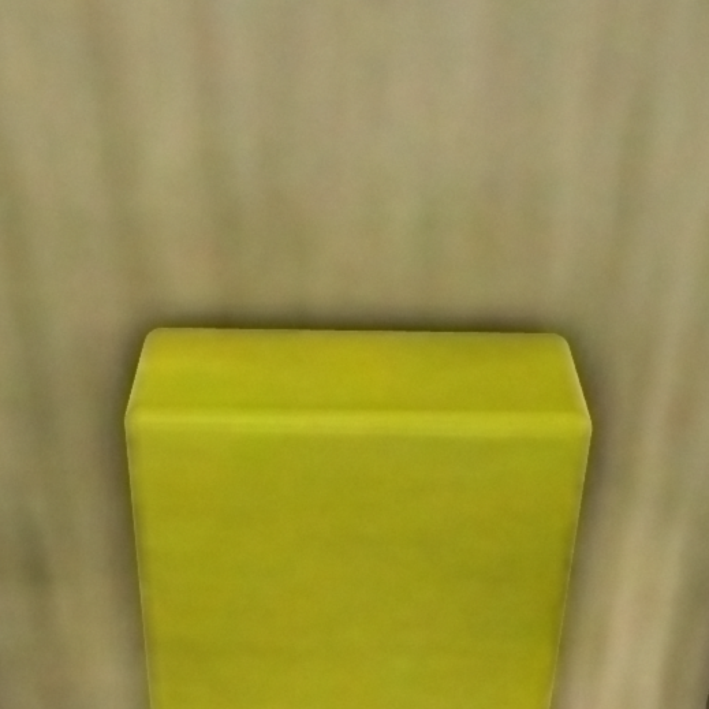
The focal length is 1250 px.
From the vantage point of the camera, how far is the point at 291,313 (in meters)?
0.083

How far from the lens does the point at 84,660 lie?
9.9 cm

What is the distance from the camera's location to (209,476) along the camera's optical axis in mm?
75

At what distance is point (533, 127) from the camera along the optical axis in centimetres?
7.6

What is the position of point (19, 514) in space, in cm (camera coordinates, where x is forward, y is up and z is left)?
(9.1, -1.2, 2.5)

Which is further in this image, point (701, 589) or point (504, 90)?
point (701, 589)

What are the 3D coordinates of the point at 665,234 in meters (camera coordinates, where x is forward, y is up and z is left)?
(0.080, 0.008, -0.020)

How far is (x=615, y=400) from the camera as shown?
8.7 cm

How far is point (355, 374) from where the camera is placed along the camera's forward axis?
0.077 m

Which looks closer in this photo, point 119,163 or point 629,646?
point 119,163

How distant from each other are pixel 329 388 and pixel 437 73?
0.020 meters

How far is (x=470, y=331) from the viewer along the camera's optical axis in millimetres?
83

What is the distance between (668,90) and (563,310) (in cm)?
1.6

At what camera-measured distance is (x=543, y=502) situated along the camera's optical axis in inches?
3.01

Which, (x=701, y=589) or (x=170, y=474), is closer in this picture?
(x=170, y=474)

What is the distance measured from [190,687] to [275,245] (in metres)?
0.031

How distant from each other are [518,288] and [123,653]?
0.144ft

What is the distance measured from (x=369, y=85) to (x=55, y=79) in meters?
0.019

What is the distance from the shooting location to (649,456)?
0.089 metres

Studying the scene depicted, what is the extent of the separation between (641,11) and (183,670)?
2.01 inches

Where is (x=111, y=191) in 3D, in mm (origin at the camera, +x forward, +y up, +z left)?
(78, 10, 15)
